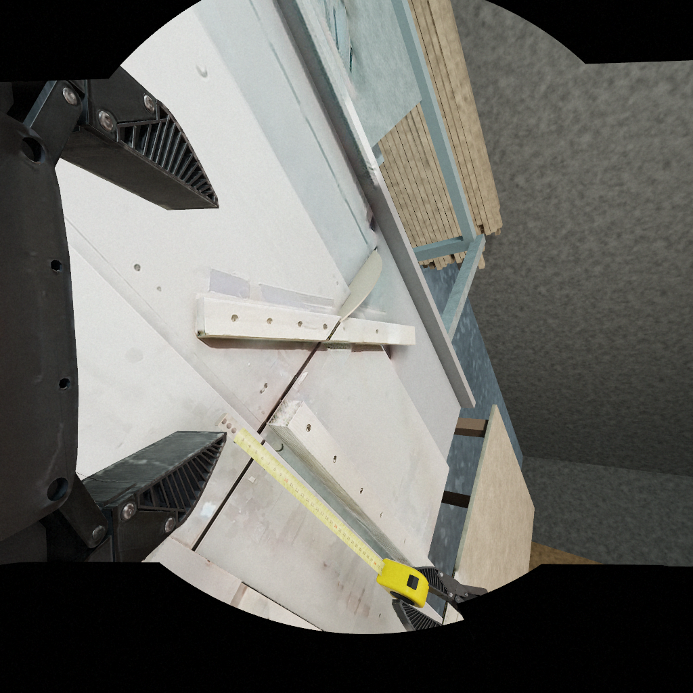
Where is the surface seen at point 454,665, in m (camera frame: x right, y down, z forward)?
(0.004, 0.012, 0.013)

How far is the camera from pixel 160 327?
1.114ft

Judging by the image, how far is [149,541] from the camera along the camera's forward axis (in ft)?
0.389

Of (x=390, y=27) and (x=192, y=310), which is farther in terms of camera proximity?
(x=390, y=27)

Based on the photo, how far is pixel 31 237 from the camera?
0.219 ft

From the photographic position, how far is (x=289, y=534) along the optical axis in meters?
0.430

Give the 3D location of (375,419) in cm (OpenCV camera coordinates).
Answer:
(5.3, 13.1, 62.6)

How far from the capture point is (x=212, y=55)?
1.320 feet

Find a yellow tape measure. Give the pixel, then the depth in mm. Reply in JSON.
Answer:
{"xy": [393, 580], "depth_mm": 452}

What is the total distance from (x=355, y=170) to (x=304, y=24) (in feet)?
0.697

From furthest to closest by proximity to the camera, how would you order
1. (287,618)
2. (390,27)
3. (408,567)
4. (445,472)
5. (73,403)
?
(390,27) → (445,472) → (408,567) → (287,618) → (73,403)

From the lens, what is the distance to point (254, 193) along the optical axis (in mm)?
439

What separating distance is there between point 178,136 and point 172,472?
127 mm

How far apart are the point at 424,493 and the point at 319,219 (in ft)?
1.966

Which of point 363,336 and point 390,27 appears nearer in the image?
point 363,336

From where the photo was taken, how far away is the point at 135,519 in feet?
0.368

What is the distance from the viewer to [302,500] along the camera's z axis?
0.375 meters

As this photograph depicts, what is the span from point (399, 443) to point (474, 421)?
805 millimetres
